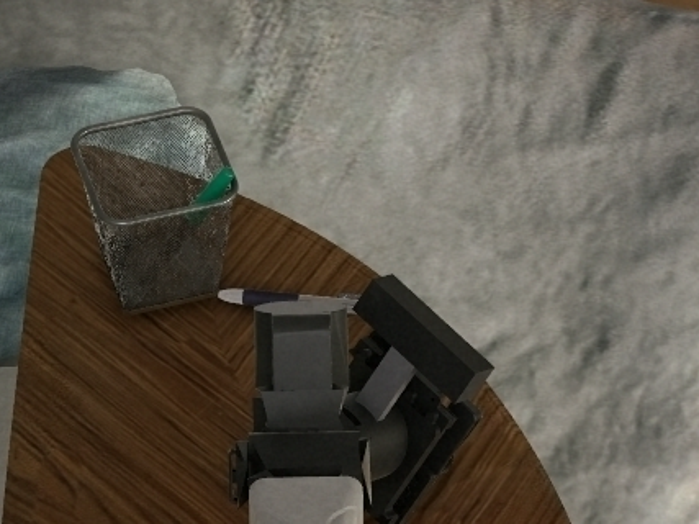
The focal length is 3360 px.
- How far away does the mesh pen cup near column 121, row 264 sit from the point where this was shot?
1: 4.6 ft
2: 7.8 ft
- 2
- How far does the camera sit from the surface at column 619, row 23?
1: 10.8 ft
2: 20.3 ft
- 1
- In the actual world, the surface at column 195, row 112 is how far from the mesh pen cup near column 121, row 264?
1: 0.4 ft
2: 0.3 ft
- 1
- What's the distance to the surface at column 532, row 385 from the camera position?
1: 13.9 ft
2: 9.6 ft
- 2
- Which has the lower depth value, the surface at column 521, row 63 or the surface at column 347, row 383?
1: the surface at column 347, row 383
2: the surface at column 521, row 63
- 1
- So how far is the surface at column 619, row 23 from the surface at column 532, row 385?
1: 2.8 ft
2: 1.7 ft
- 2
